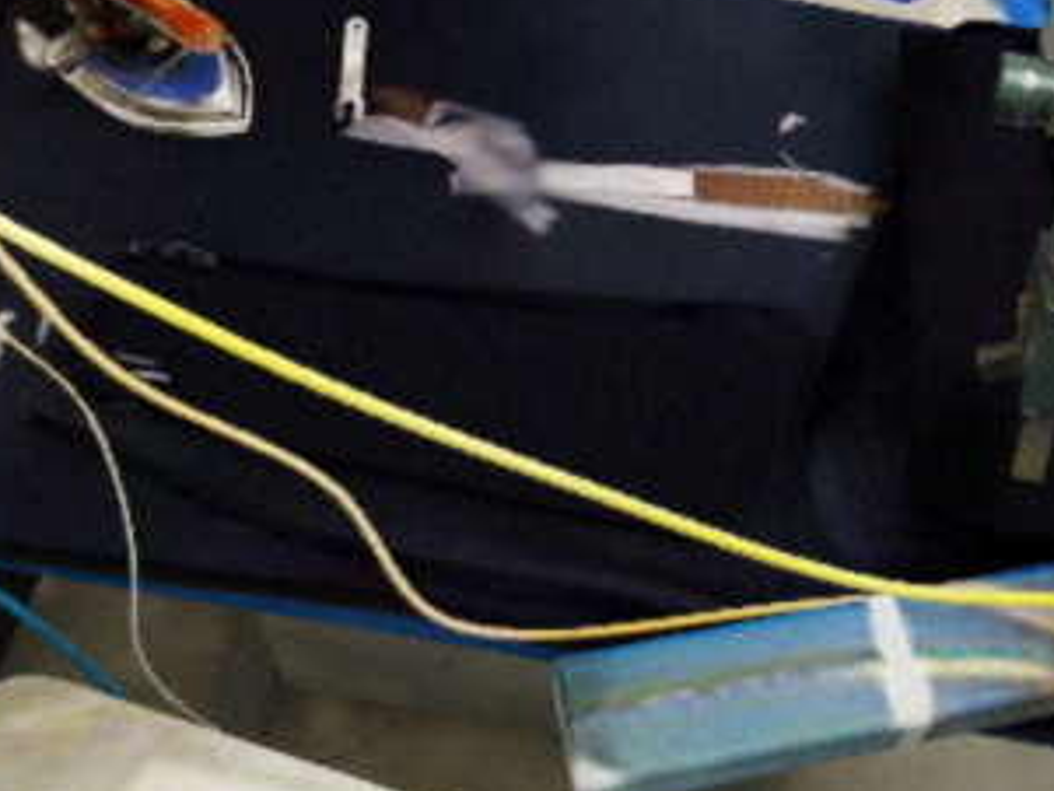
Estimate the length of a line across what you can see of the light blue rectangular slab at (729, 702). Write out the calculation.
Physical size: about 25.5 cm
Opposite edges: (564, 736), (888, 671)
Apparent size = sqrt((888 - 564)^2 + (736 - 671)^2) = 330 px
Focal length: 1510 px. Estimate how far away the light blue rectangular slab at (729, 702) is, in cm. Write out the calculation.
Depth = focal length * physical size / apparent size = 1510 * 25.5 / 330 = 116.7 cm
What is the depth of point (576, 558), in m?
1.259
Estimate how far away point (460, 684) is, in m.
1.805
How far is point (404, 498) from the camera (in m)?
1.266
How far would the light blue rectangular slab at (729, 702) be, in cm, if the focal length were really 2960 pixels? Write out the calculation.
Depth = focal length * physical size / apparent size = 2960 * 25.5 / 330 = 228.7 cm
